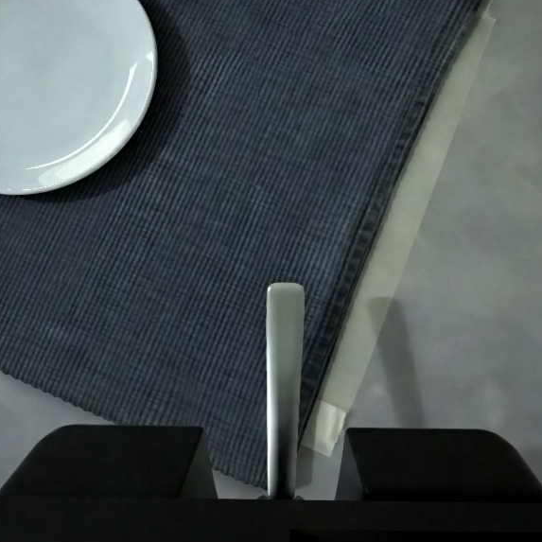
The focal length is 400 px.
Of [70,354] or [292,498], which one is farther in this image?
[70,354]

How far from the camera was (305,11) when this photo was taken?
0.756 feet

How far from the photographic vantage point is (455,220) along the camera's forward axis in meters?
0.210

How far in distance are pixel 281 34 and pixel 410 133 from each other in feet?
0.305

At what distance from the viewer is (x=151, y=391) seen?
205mm

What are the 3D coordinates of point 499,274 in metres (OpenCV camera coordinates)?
(0.118, 0.002, 0.204)

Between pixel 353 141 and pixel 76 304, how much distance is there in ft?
0.563

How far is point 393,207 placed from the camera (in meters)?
0.213

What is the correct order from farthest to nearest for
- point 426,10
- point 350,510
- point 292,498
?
1. point 426,10
2. point 292,498
3. point 350,510

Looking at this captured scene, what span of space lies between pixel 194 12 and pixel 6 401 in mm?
239

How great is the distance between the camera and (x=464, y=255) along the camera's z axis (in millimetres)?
207

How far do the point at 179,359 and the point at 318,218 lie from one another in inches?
4.04

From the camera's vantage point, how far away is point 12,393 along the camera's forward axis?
0.213 meters

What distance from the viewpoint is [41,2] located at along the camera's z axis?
0.233 metres

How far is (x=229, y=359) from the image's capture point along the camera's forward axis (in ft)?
0.666

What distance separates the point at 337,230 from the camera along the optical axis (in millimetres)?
208

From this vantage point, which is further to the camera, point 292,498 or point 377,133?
point 377,133

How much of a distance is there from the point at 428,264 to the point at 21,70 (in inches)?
9.66

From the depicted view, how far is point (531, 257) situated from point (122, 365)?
0.218 metres

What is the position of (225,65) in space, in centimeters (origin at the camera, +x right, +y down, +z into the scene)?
(-2.5, -11.6, 22.9)

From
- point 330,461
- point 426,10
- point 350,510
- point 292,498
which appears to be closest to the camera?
point 350,510

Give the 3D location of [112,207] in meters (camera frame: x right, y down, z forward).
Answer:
(-0.086, -0.034, 0.221)
